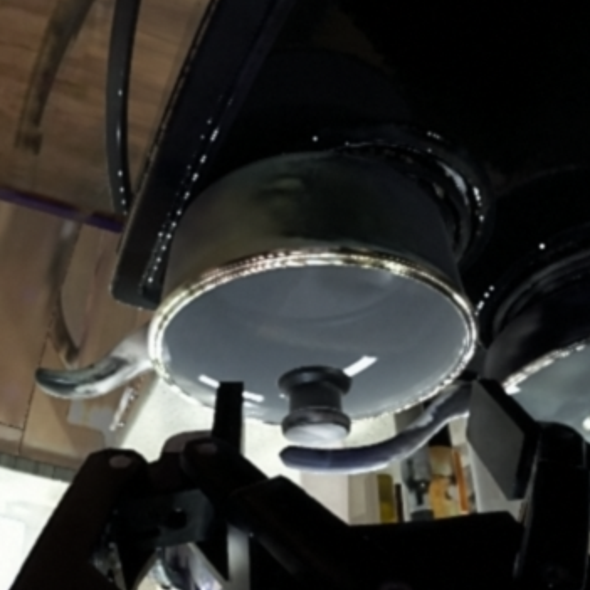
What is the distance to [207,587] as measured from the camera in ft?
2.632

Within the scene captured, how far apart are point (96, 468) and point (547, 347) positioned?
1.136 feet

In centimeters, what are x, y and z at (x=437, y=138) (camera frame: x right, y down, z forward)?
(8.5, -9.3, 30.2)

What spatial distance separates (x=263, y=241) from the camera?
0.248 metres

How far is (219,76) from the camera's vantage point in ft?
0.860

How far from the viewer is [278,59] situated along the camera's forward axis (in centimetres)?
26.5

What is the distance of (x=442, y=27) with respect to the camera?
0.248 m

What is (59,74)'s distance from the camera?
1.192m

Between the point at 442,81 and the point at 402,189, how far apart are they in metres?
0.066

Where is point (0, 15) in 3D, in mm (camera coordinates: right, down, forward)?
(-705, -675, 1039)

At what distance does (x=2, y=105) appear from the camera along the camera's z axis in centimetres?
124.3

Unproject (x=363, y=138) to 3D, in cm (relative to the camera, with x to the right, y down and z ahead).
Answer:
(4.0, -9.1, 30.2)

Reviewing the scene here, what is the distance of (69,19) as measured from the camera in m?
1.074

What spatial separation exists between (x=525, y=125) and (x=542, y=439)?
0.791ft

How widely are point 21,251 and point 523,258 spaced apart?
129.5 centimetres

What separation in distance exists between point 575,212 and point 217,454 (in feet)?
1.128

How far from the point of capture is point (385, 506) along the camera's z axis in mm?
892
